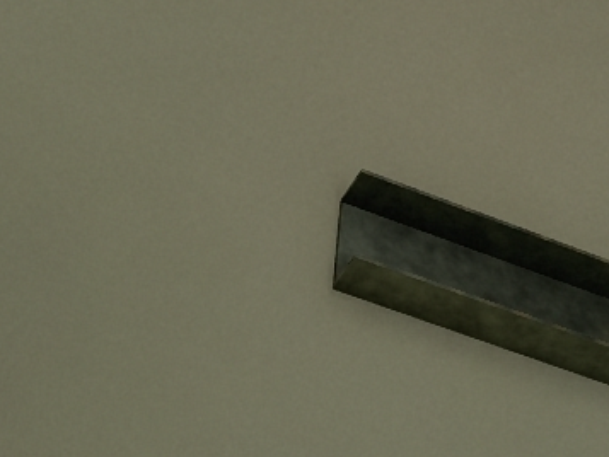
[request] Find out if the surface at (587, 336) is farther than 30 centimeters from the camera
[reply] No
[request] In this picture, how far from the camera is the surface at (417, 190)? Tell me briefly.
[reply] Around 19.6 centimeters.
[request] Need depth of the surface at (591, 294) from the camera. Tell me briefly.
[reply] Somewhere near 20.5 centimeters.
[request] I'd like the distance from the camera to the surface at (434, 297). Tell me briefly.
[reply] 19.0 centimeters or so.
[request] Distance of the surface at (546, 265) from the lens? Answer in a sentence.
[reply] Its depth is about 20.3 centimeters.
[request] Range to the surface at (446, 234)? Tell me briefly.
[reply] Roughly 20.0 centimeters.
